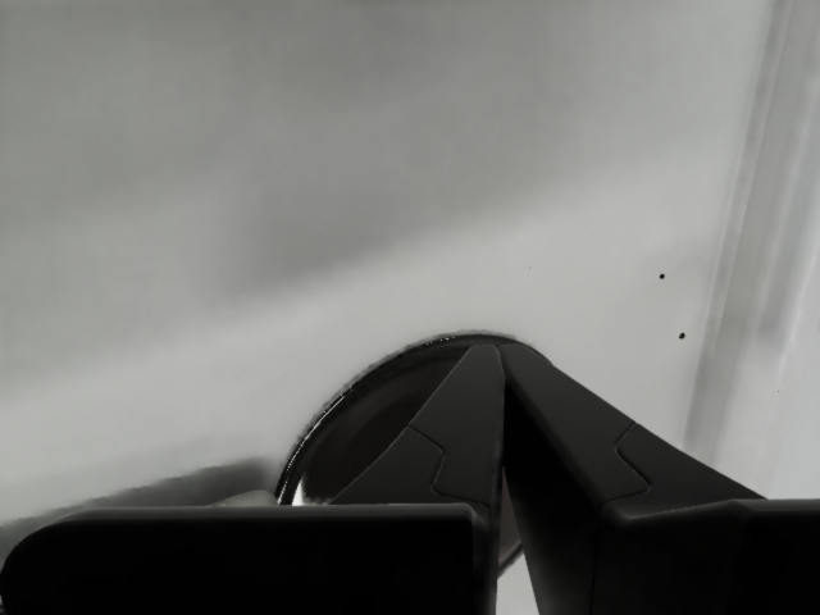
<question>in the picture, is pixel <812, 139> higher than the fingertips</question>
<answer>Yes.</answer>
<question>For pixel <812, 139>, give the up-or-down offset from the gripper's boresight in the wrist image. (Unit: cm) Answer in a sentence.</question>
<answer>Offset is 2.4 centimetres up.</answer>
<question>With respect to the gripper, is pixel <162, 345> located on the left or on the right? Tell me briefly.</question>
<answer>From what I can see, left.</answer>
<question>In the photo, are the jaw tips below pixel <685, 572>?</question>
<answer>No.</answer>
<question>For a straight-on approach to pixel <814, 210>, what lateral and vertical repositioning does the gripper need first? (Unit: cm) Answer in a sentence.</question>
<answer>Adjust 9.4 centimetres to the right and 0.5 centimetres up.</answer>
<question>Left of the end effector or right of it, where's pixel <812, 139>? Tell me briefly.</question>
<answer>Easy: right.</answer>
